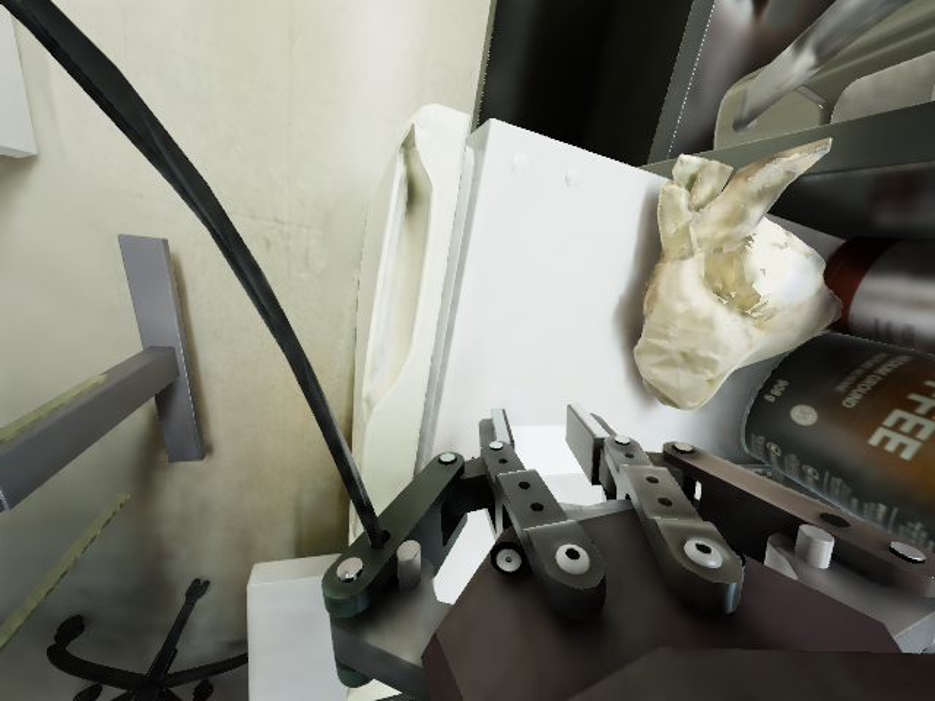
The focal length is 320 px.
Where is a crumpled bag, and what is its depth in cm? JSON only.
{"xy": [734, 292], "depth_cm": 19.2}
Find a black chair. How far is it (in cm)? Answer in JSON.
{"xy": [152, 684], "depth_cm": 106.7}
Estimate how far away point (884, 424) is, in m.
0.245
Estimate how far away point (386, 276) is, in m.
0.212
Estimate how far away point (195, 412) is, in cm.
86.3
